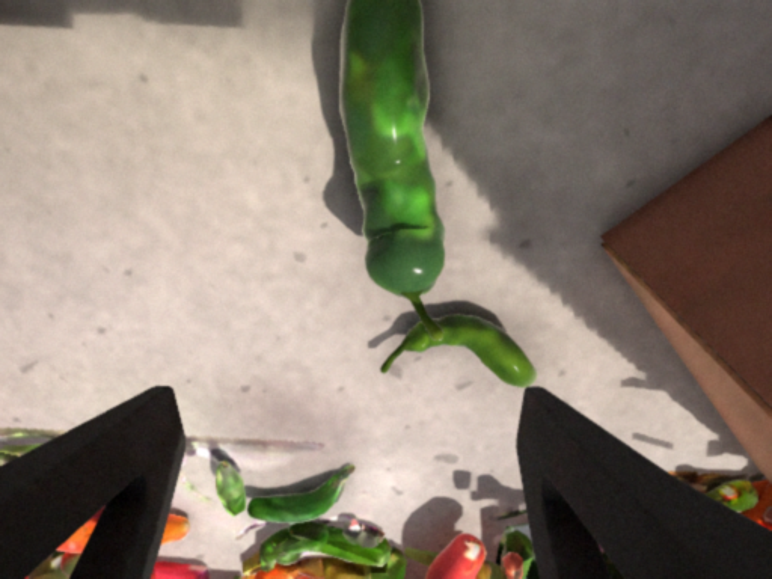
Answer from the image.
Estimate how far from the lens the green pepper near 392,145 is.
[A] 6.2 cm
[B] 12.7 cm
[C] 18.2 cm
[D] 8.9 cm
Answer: C
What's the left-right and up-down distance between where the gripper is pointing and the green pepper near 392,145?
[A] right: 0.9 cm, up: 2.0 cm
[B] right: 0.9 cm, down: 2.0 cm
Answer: A
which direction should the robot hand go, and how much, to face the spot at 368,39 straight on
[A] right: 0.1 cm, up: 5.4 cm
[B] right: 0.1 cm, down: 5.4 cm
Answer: A
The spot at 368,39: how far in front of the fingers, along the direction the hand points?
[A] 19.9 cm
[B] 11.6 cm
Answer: B
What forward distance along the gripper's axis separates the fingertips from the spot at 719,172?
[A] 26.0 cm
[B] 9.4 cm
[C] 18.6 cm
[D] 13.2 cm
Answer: D
